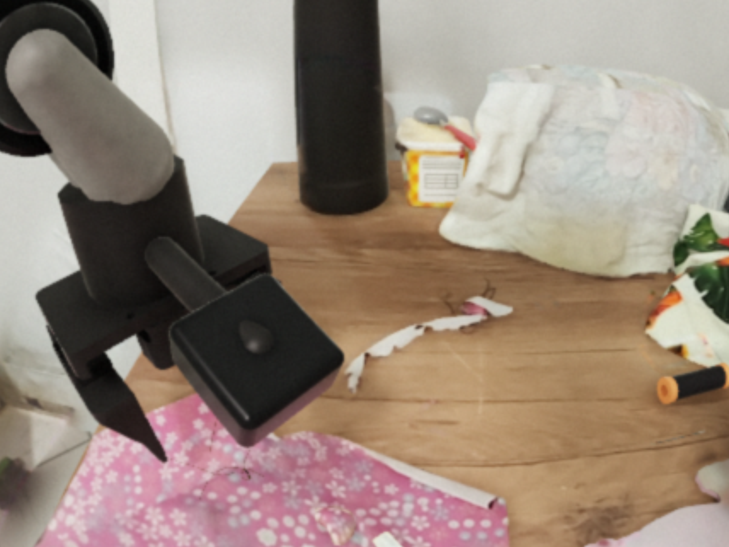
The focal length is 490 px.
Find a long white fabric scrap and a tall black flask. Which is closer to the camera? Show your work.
Long white fabric scrap: at (472, 304), depth ≈ 39.4 cm
Tall black flask: at (331, 84), depth ≈ 47.9 cm
Depths: 39.4 < 47.9
Closer: long white fabric scrap
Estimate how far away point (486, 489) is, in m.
0.249
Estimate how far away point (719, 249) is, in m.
0.401
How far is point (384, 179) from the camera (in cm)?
56.5
